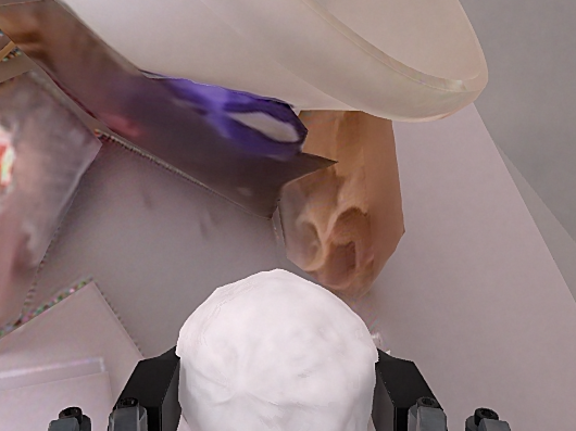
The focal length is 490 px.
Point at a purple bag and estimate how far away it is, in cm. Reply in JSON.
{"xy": [236, 125], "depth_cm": 31.6}
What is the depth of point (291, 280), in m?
0.161
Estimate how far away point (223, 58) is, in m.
0.239
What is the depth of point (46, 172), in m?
0.284
